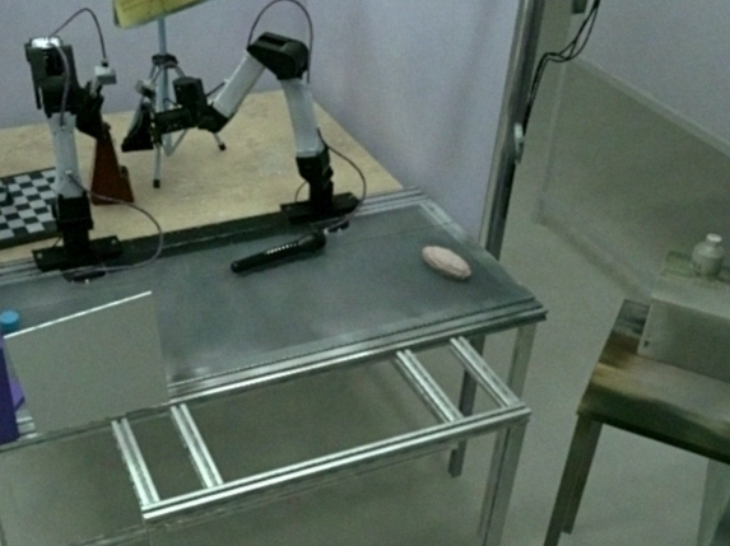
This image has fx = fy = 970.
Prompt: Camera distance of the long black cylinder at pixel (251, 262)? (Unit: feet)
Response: 7.2 feet

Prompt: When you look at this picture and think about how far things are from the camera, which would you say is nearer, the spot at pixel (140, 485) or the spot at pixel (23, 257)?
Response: the spot at pixel (140, 485)

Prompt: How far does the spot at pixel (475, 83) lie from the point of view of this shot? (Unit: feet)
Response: 7.4 feet

